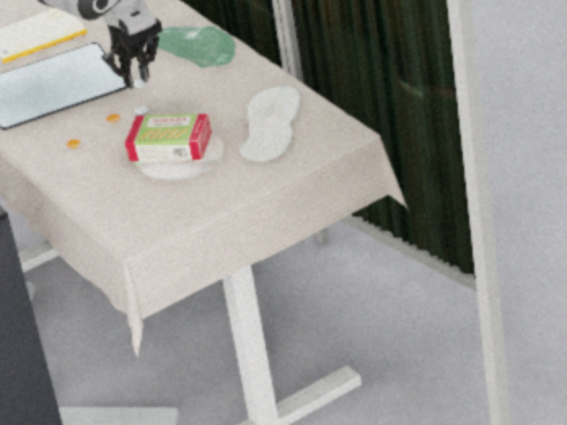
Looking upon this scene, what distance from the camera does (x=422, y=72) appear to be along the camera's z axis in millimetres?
4450

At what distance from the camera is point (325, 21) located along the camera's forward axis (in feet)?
15.213

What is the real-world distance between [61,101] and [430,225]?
924mm

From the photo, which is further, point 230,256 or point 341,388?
point 341,388

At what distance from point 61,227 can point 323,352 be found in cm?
86.3

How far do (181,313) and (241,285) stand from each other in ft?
2.207

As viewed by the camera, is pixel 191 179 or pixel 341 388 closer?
pixel 191 179

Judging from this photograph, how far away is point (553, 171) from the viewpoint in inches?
205.00

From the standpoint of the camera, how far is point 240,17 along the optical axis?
4.934 m

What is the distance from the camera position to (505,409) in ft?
13.131

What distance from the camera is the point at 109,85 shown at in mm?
4445

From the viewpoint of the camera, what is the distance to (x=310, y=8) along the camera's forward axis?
465.7cm

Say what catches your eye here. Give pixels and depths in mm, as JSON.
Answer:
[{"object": "whiteboard", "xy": [30, 95], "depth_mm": 4458}, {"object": "cream book", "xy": [23, 43], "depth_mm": 4646}, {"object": "white round plate", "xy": [163, 168], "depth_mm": 4142}, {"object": "green spray bottle", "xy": [207, 41], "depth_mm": 4391}]

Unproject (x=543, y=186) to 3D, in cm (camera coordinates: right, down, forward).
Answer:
(65.8, -6.6, 516.1)

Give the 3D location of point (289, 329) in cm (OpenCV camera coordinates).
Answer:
(1.3, 27.9, 483.1)

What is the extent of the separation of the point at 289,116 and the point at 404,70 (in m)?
0.377

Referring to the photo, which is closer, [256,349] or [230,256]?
[230,256]

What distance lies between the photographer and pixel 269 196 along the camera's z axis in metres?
4.053
